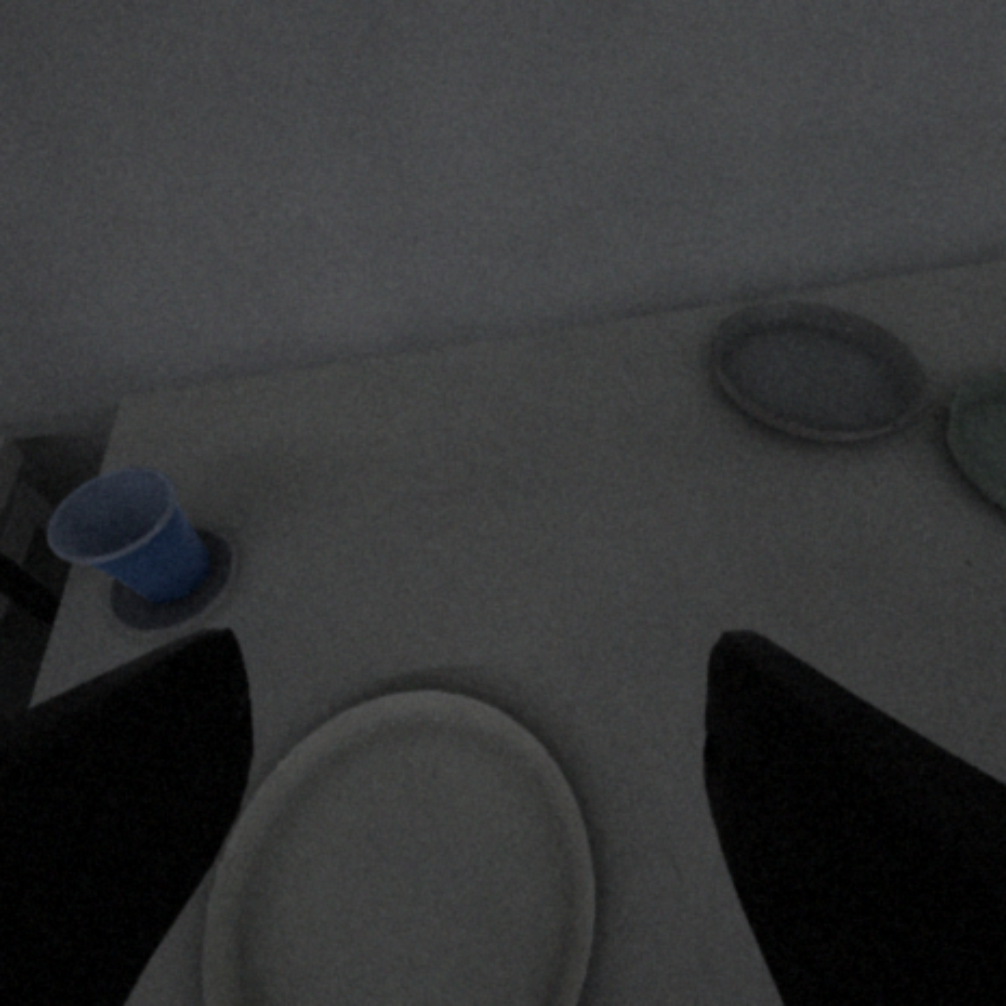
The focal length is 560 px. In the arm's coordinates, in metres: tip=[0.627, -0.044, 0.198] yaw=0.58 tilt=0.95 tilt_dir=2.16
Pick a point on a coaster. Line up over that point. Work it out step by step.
Coaster: pixel (206, 598)
Where the gripper would land: (518, 872)
Offset right in the image ≈ -0.216 m
Offset up in the image ≈ 0.157 m
Image right, in the arm's axes = (cos(yaw), sin(yaw)) = (cos(0.58), sin(0.58)) = (0.836, 0.548)
Image up, in the arm's axes = (-sin(yaw), cos(yaw)) = (-0.548, 0.836)
Move = offset right * image right + offset up * image up = -0.216 * (0.836, 0.548) + 0.157 * (-0.548, 0.836) = (-0.267, 0.013) m
New position = tip + move = (0.627, -0.044) + (-0.267, 0.013) = (0.360, -0.031) m
Length of the move = sqrt((-0.267)^2 + 0.013^2) = 0.267 m
Lined up before the move (within 0.02 m)? 0.267 >= 0.02, so no
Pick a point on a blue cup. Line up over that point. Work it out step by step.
Blue cup: pixel (94, 518)
Where the gripper would land: (518, 872)
Offset right in the image ≈ -0.272 m
Offset up in the image ≈ 0.184 m
Image right, in the arm's axes = (cos(yaw), sin(yaw)) = (cos(0.58), sin(0.58)) = (0.836, 0.548)
Image up, in the arm's axes = (-sin(yaw), cos(yaw)) = (-0.548, 0.836)
Move = offset right * image right + offset up * image up = -0.272 * (0.836, 0.548) + 0.184 * (-0.548, 0.836) = (-0.328, 0.005) m
New position = tip + move = (0.627, -0.044) + (-0.328, 0.005) = (0.299, -0.039) m
Length of the move = sqrt((-0.328)^2 + 0.005^2) = 0.328 m
Lined up before the move (within 0.02 m)? 0.328 >= 0.02, so no
